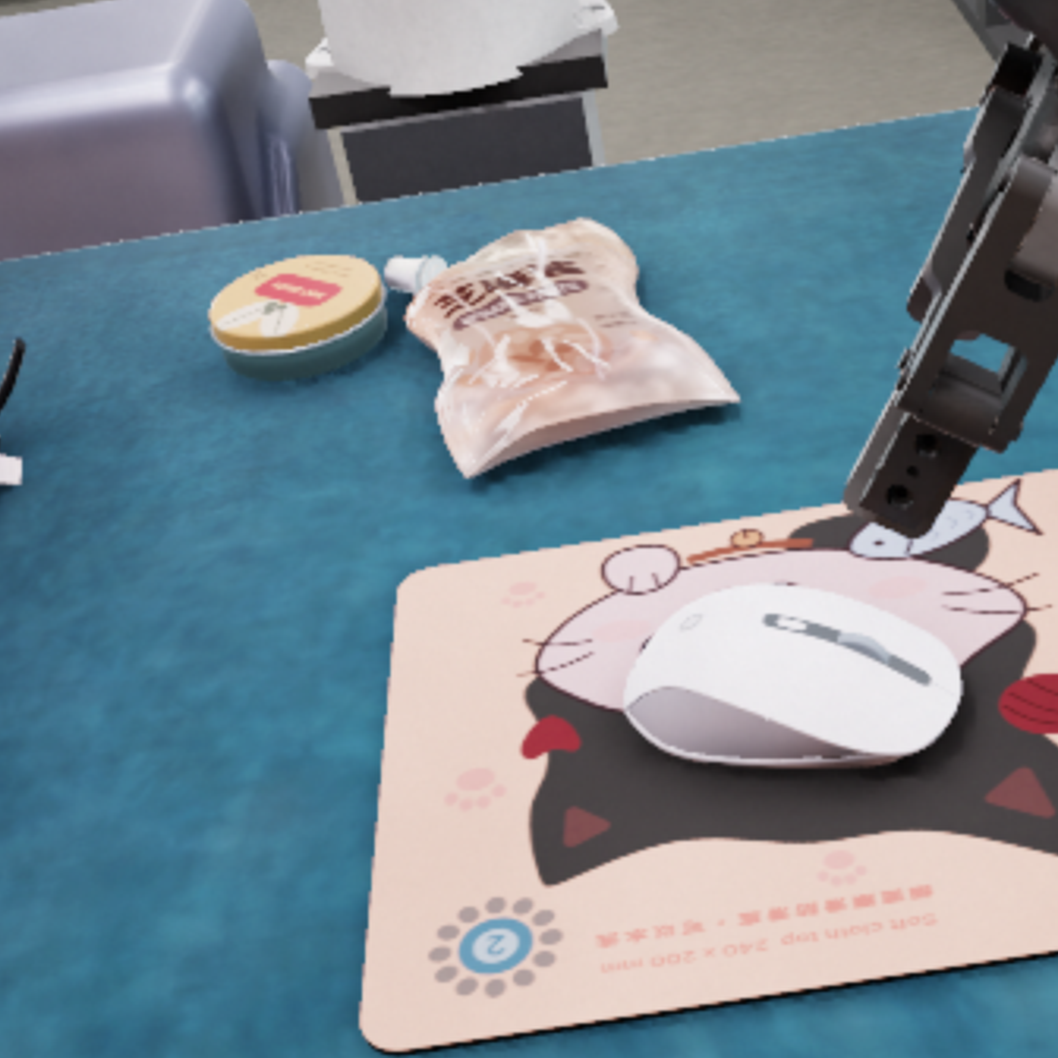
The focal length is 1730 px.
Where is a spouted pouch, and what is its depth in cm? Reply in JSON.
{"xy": [587, 360], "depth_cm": 66.5}
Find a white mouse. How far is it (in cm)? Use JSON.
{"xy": [713, 678], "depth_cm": 48.7}
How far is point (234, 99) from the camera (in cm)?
108.7
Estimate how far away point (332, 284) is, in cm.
75.4
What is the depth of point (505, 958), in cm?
44.6
